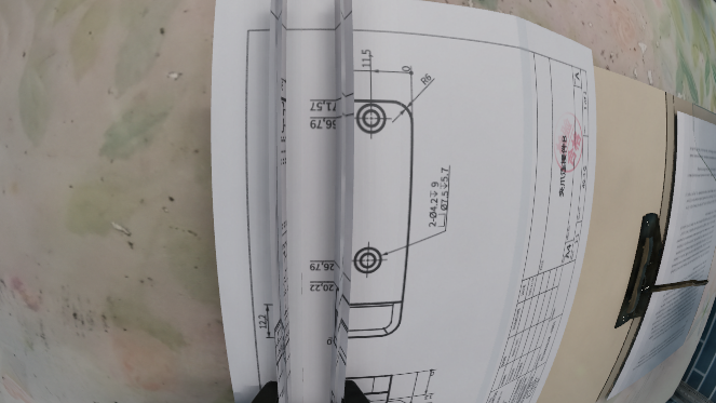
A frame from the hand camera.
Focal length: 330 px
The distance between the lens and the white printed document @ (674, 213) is 15.5 cm.
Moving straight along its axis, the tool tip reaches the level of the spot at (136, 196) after 4.9 cm.
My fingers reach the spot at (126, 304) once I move 9.8 cm left, 0.3 cm up and 4.9 cm forward.
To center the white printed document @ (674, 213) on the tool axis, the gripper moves 32.5 cm right and 3.4 cm up.
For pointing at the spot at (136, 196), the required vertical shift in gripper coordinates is up.
